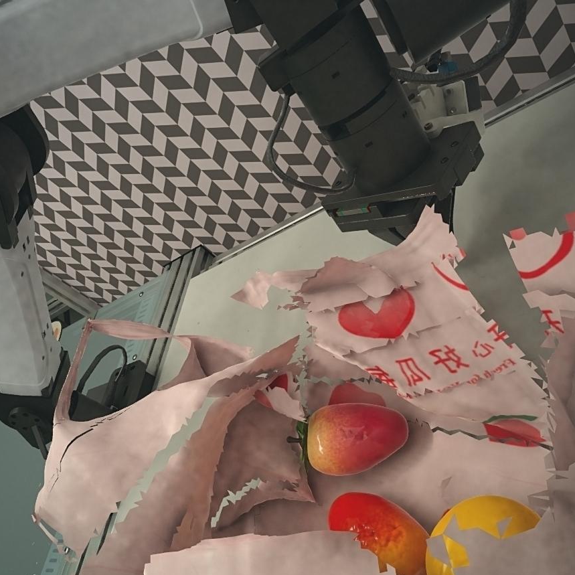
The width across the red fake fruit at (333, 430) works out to 4.9 cm.
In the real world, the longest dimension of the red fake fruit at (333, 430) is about 7.7 cm.
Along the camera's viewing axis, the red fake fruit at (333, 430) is 35.0 cm out.
